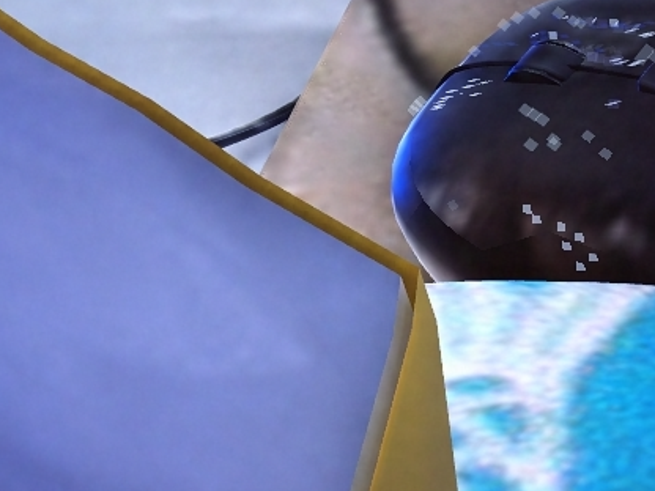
**Question:** Depth estimate for the point at (566, 145), please.
**Answer:** 57.9 cm

**Question:** how far away is the point at (299, 156) from the camera in this shot
**Answer:** 62.4 cm

**Question:** Which sits closer to the camera, the point at (366, 293) or the point at (602, 177), in this frame?
**Answer:** The point at (366, 293)

**Question:** distance from the point at (299, 156) to the point at (366, 293)?
**Answer:** 38.9 cm

**Question:** checking depth order, the point at (555, 173) or the point at (54, 318) nearer the camera?
**Answer:** The point at (54, 318)

